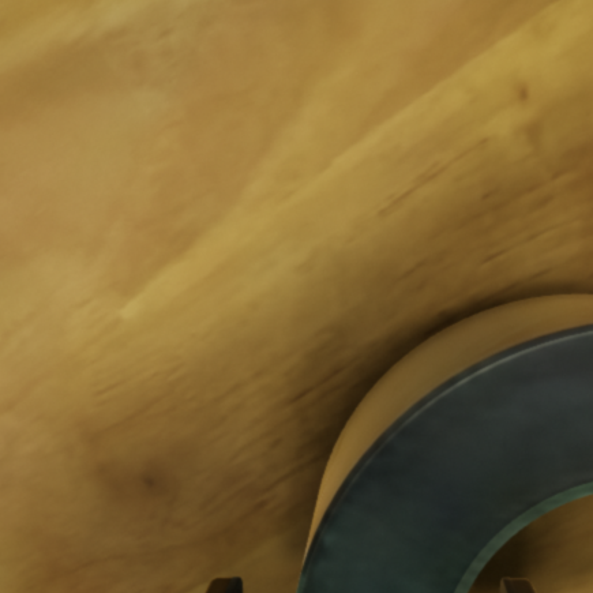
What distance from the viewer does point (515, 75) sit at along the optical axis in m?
0.143

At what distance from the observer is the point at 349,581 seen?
0.114m

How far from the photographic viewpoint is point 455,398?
0.107m

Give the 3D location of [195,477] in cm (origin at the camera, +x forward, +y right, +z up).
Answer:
(16.7, -2.6, -5.1)

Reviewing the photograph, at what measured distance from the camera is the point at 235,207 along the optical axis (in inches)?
6.19

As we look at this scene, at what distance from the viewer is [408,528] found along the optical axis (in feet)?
0.364

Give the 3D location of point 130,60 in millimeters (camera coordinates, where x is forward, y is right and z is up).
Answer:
(158, -39, 57)

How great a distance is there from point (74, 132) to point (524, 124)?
114 mm

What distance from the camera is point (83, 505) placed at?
172mm

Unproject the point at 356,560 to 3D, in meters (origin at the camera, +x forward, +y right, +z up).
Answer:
(0.113, 0.013, -0.053)

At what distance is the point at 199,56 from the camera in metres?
0.155

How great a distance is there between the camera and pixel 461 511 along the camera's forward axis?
0.357 ft

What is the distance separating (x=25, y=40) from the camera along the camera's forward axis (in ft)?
0.528

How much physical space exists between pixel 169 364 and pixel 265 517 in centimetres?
5.0
